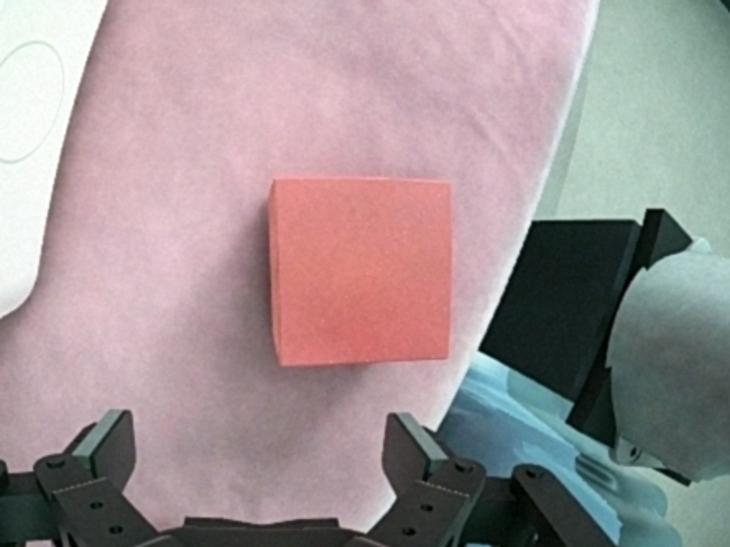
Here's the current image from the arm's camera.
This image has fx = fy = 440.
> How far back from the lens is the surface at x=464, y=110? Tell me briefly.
That's 248 mm.
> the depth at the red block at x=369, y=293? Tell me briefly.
The red block at x=369, y=293 sits about 172 mm away.
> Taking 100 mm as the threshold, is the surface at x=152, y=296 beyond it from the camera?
yes
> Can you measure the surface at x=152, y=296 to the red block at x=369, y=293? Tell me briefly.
Roughly 120 mm in a straight line.
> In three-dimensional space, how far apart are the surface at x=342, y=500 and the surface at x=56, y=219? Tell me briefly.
239 mm
